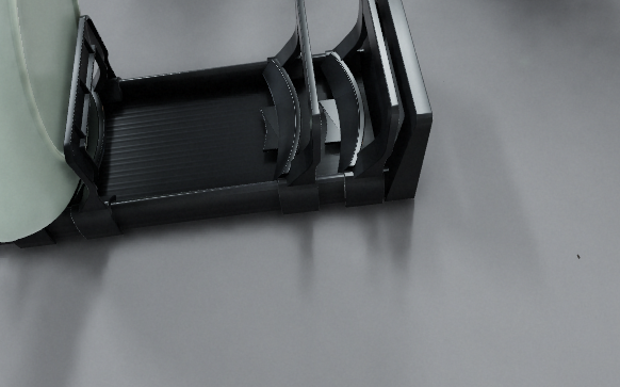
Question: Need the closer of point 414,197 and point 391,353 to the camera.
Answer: point 391,353

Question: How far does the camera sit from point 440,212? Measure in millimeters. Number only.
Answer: 294

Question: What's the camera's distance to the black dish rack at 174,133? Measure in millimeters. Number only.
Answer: 331

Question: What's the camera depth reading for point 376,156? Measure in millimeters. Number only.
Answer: 273

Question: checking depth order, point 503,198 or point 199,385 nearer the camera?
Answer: point 199,385

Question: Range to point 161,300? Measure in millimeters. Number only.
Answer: 277

